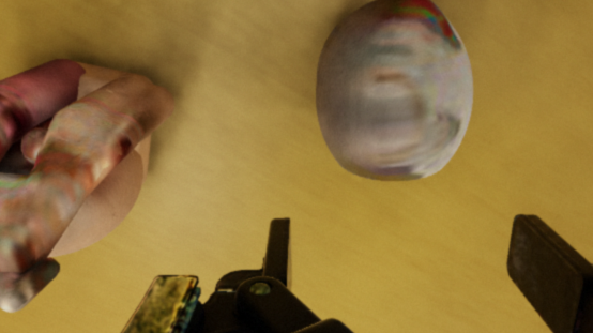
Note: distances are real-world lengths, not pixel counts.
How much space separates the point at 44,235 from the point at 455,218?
0.220 meters

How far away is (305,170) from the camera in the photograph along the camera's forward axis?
283mm

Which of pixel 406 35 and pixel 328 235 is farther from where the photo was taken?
pixel 328 235

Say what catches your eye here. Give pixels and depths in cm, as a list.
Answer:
- whitish rounded toy (422, 80): 17.0 cm

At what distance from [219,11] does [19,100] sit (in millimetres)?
105

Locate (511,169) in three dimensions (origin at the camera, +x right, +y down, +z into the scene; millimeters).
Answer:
(120, 2, 281)

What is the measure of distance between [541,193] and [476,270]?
0.060 meters

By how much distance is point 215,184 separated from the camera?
287 mm

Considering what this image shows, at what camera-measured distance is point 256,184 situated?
0.287 m

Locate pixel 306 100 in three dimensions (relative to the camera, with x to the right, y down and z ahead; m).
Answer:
(0.005, -0.036, 0.266)

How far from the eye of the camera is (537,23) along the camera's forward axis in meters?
0.250

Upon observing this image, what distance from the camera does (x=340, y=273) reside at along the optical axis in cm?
31.0

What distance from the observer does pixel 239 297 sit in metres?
0.110

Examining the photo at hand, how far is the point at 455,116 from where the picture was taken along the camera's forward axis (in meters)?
0.179

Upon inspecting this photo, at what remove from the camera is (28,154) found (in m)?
0.190

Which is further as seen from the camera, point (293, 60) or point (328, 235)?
point (328, 235)

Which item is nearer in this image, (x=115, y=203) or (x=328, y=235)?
(x=115, y=203)

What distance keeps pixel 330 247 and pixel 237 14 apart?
147 millimetres
